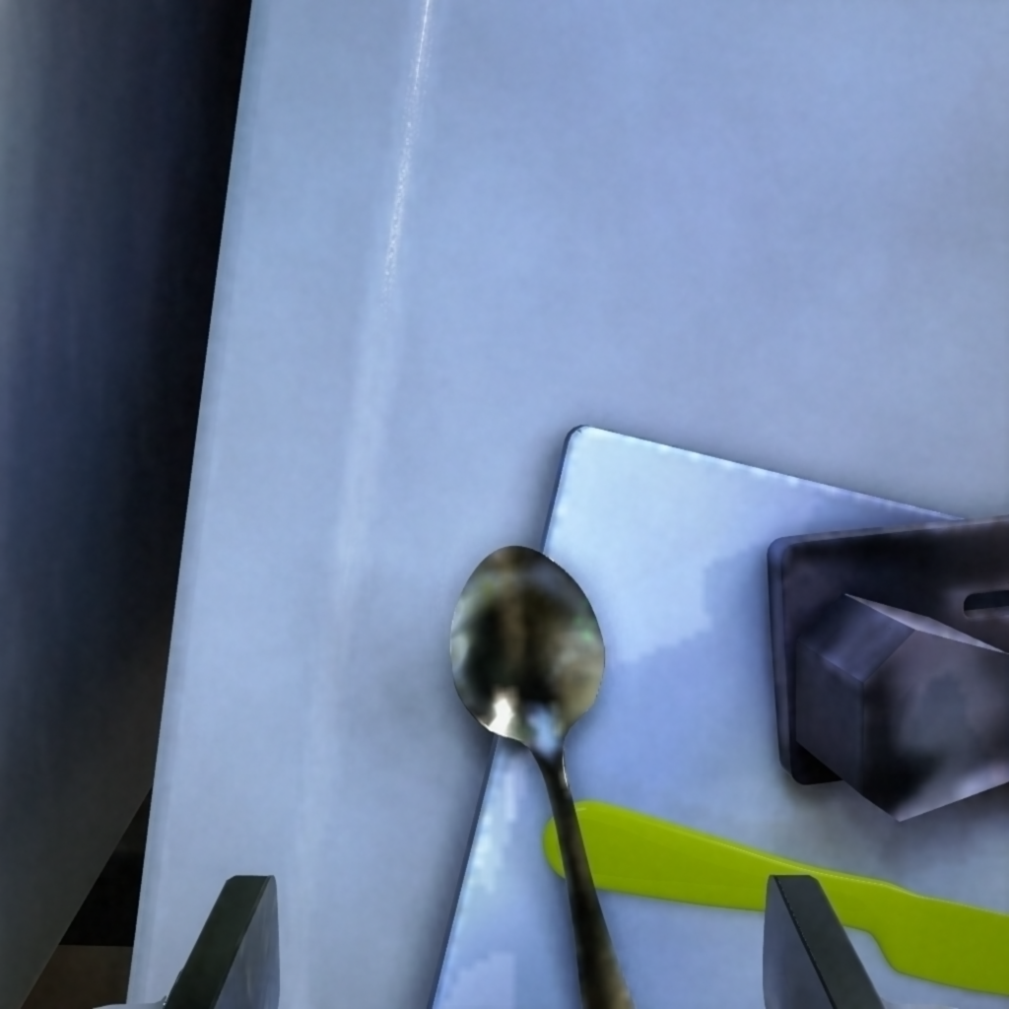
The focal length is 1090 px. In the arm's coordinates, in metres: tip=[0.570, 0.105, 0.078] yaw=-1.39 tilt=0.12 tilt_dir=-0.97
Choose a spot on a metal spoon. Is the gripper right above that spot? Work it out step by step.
Metal spoon: at (504, 669)
Going straight down, the gripper lands at: (467, 702)
Gap right in the picture ≈ 0.009 m
Gap up in the picture ≈ 0.012 m
Picture right, in the arm's axes = (cos(yaw), sin(yaw)) = (cos(-1.39), sin(-1.39)) = (0.180, -0.984)
Picture up, in the arm's axes = (-sin(yaw), cos(yaw)) = (0.984, 0.180)
Move = gap right × picture right + gap up × picture up = 0.009 × (0.180, -0.984) + 0.012 × (0.984, 0.180) = (0.013, -0.007) m
Target = tip + move = (0.570, 0.105) + (0.013, -0.007) = (0.583, 0.098) m
Length of the move = √(0.013² + (-0.007)²) = 0.015 m
Lined up (within 0.02 m)? 0.015 < 0.02, so yes
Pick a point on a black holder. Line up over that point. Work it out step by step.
Black holder: at (879, 616)
Going straight down, the gripper lands at: (467, 702)
Gap right in the picture ≈ 0.090 m
Gap up in the picture ≈ 0.028 m
Picture right, in the arm's axes = (cos(yaw), sin(yaw)) = (cos(-1.39), sin(-1.39)) = (0.180, -0.984)
Picture up, in the arm's axes = (-sin(yaw), cos(yaw)) = (0.984, 0.180)
Move = gap right × picture right + gap up × picture up = 0.090 × (0.180, -0.984) + 0.028 × (0.984, 0.180) = (0.044, -0.084) m
Target = tip + move = (0.570, 0.105) + (0.044, -0.084) = (0.614, 0.021) m
Length of the move = √(0.044² + (-0.084)²) = 0.095 m
Already lined up (within 0.02 m)? 0.095 ≥ 0.02, so no
